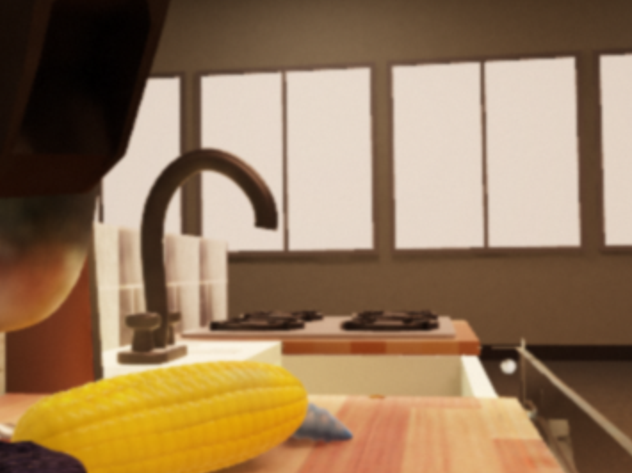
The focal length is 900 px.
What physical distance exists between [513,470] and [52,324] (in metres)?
0.252

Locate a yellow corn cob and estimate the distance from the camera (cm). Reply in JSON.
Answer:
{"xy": [173, 408], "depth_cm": 23.8}

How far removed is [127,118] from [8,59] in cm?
2.5

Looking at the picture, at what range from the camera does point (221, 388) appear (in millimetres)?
251

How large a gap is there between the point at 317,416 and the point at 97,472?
0.097 meters

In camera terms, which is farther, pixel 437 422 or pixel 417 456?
pixel 437 422

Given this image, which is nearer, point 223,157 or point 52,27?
point 52,27

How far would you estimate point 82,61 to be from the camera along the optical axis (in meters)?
0.145

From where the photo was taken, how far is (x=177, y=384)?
0.243 metres

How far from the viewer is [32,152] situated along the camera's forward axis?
0.131 m

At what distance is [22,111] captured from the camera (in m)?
0.125

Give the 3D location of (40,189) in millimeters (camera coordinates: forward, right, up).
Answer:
(140, -43, 7)

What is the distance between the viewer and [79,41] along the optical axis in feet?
0.468

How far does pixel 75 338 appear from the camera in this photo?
43.4 cm

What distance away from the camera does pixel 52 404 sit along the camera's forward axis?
22.5 cm

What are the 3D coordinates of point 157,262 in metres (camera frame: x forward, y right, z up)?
(0.601, -0.106, -0.017)

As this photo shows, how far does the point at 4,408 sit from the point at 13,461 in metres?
0.226
